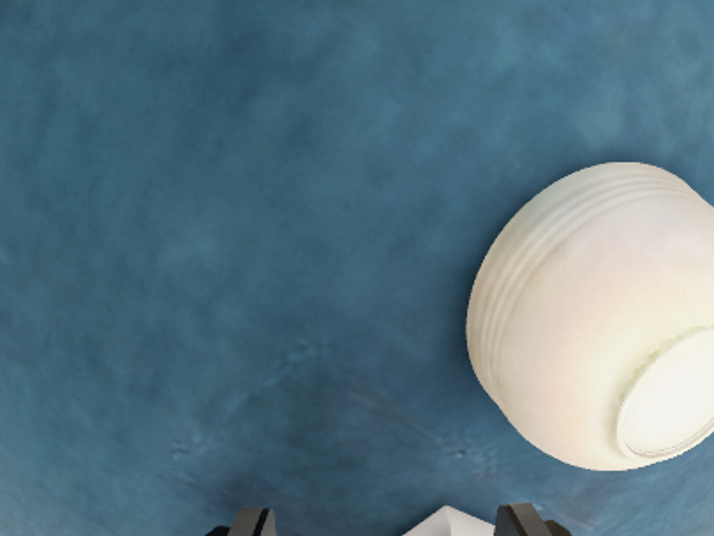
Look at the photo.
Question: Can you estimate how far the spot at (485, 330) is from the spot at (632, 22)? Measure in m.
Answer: 0.118

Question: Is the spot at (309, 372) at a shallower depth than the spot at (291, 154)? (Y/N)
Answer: N

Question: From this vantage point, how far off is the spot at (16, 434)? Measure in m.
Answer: 0.198

